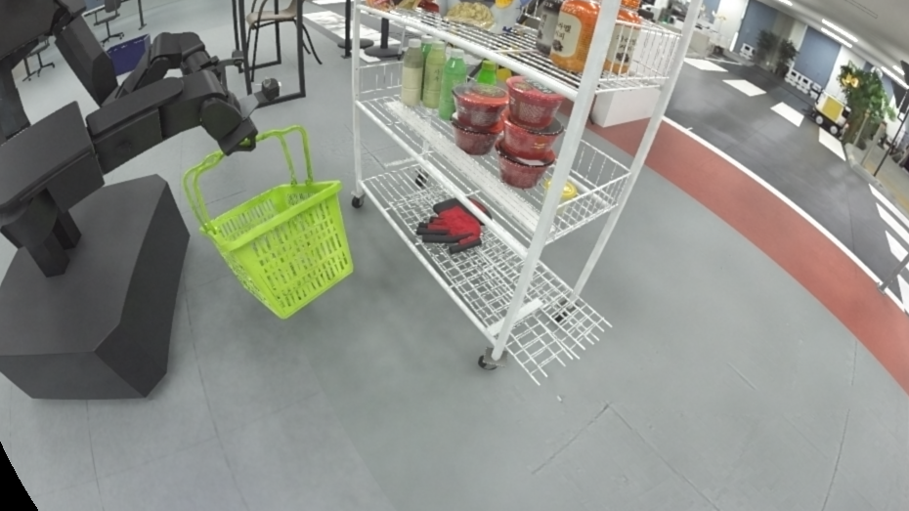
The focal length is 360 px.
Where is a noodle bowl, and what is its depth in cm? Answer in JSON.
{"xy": [532, 140], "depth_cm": 62.2}
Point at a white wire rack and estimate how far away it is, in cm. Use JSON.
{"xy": [492, 356], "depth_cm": 76.1}
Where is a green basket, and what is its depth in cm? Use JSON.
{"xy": [240, 257], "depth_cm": 51.2}
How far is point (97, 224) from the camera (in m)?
0.587
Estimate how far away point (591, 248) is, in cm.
117.2
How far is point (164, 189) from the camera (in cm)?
73.7
